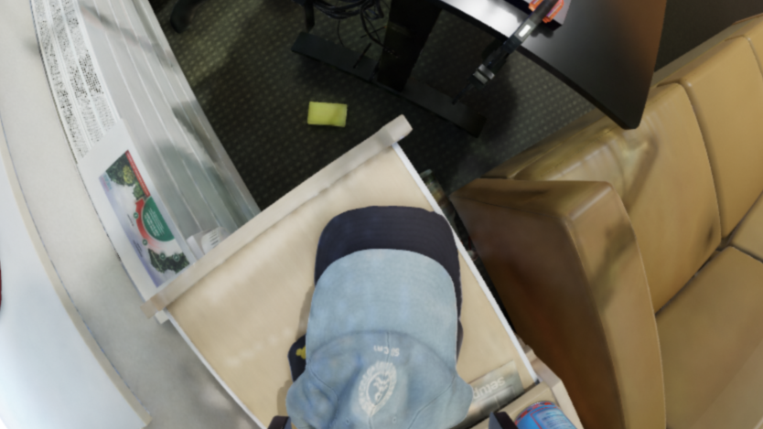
Question: vertical gripper-frame offset to the open top drawer seen at column 257, row 273?
Answer: up: 0.044 m

Question: Sideways distance, fingertips to the open top drawer seen at column 257, row 273?
Answer: left: 0.137 m

Question: Is the gripper lined up with the blue cap seen at column 391, row 331 to within 0.03 m?
Answer: yes

Question: Give the horizontal offset in the image from the fingertips to pixel column 370, row 384.
Answer: left: 0.009 m

Question: How deep is the blue cap seen at column 391, row 331 relative to the fingertips, in the gripper's pointing direction?
Answer: 0.182 m

